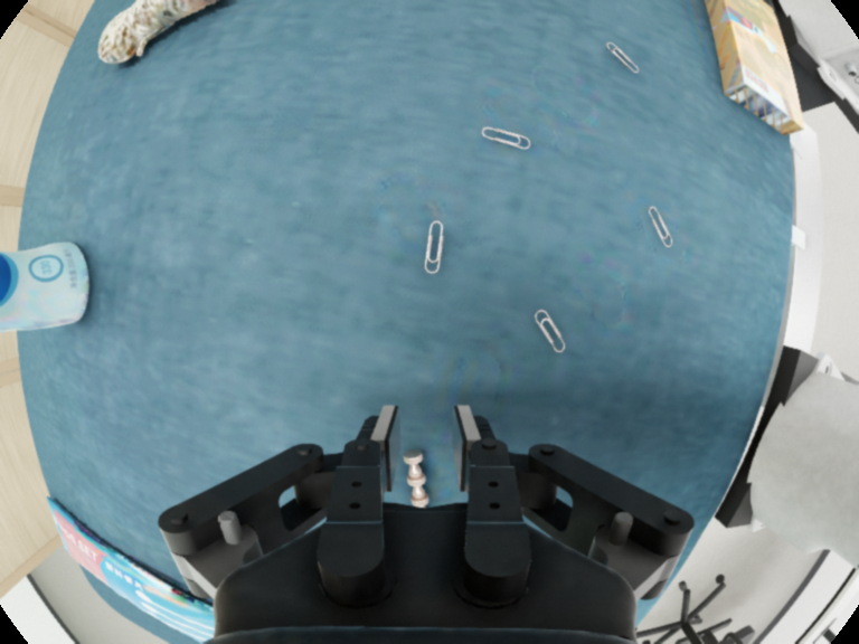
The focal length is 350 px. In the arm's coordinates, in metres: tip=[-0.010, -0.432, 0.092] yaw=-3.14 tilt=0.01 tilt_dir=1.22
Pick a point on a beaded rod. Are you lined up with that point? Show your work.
Beaded rod: at (417, 495)
Going straight down, the gripper lands at: (427, 392)
Gap right in the picture ~ -0.006 m
Gap up in the picture ~ -0.065 m
Picture right, in the arm's axes = (cos(yaw), sin(yaw)) = (cos(-3.14), sin(-3.14)) = (-1.000, -0.002)
Picture up, in the arm's axes = (-sin(yaw), cos(yaw)) = (0.002, -1.000)
Move = gap right * picture right + gap up * picture up = -0.006 * (-1.000, -0.002) + (-0.065) * (0.002, -1.000) = (0.006, 0.065) m
Target = tip + move = (-0.010, -0.432) + (0.006, 0.065) = (-0.004, -0.367) m
Length of the move = sqrt(0.006**2 + 0.065**2) = 0.065 m
Lined up (within 0.02 m)? 0.065 >= 0.02, so no
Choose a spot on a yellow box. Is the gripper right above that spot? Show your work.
Yellow box: at (745, 79)
Going straight down, the gripper lands at: (427, 392)
Gap right in the picture ~ 0.234 m
Gap up in the picture ~ 0.225 m
Picture right, in the arm's axes = (cos(yaw), sin(yaw)) = (cos(-3.14), sin(-3.14)) = (-1.000, -0.002)
Picture up, in the arm's axes = (-sin(yaw), cos(yaw)) = (0.002, -1.000)
Move = gap right * picture right + gap up * picture up = 0.234 * (-1.000, -0.002) + 0.225 * (0.002, -1.000) = (-0.234, -0.225) m
Target = tip + move = (-0.010, -0.432) + (-0.234, -0.225) = (-0.244, -0.657) m
Length of the move = sqrt((-0.234)**2 + (-0.225)**2) = 0.325 m
Lined up (within 0.02 m)? 0.325 >= 0.02, so no
